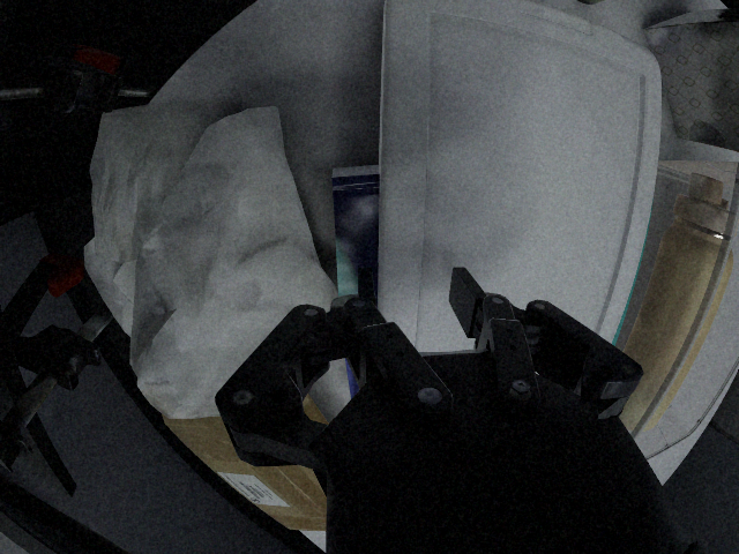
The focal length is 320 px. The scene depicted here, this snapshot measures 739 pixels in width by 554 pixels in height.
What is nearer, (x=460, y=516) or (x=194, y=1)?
(x=460, y=516)

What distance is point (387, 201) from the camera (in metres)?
0.168

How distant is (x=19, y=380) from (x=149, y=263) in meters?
0.139

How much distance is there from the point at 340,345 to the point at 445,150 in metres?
0.115

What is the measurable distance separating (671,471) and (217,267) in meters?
1.431

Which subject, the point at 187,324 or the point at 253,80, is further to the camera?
the point at 187,324

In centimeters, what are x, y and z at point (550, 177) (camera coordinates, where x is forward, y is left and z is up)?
(16.9, -10.9, 6.0)

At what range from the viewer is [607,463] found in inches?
1.33

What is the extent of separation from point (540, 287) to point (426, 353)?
13.9 cm

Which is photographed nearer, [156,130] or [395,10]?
[395,10]

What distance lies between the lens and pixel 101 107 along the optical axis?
0.117 m

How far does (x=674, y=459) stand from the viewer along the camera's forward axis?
22.75 inches

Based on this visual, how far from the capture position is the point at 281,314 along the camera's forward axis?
0.755 ft

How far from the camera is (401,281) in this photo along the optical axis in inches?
7.35

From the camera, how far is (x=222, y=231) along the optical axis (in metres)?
0.208

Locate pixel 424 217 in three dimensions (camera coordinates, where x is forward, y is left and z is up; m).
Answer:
(0.173, -0.030, 0.032)

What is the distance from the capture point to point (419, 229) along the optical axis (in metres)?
0.175
